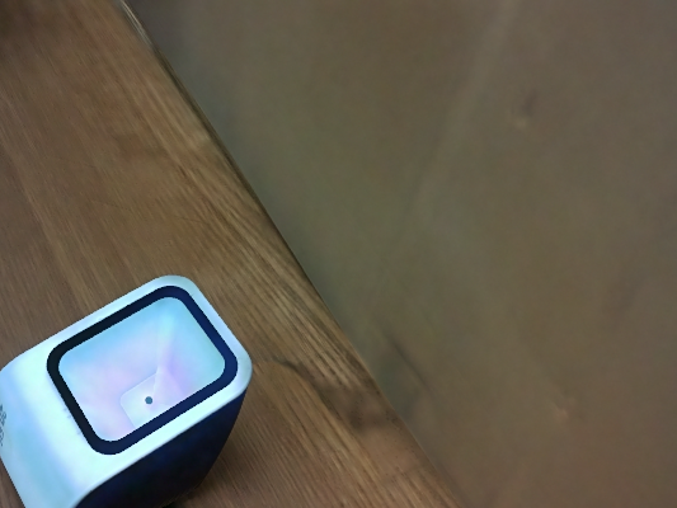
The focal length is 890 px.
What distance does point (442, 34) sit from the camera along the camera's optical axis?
474 millimetres

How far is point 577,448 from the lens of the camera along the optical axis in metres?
0.442

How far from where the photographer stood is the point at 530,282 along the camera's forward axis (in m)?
0.448

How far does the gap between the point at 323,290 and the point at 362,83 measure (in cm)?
15.7

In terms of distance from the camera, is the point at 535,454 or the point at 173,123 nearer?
the point at 535,454

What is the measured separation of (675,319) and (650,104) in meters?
0.091

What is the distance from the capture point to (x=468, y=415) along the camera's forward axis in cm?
50.9

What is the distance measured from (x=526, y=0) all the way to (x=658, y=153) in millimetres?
100

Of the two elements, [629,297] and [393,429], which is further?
[393,429]

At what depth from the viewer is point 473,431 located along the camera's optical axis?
19.99 inches

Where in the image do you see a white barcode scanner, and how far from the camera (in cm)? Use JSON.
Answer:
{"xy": [170, 412], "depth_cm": 43.2}

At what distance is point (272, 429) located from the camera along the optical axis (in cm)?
53.6

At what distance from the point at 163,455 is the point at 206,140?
1.193ft

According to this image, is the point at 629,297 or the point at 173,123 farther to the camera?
the point at 173,123

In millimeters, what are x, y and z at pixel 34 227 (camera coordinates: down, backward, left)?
(-18, -611, 211)

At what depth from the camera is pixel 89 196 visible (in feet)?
2.133

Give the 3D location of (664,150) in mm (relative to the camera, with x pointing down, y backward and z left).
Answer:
(-43, -369, -134)

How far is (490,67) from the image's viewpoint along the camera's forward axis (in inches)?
17.57
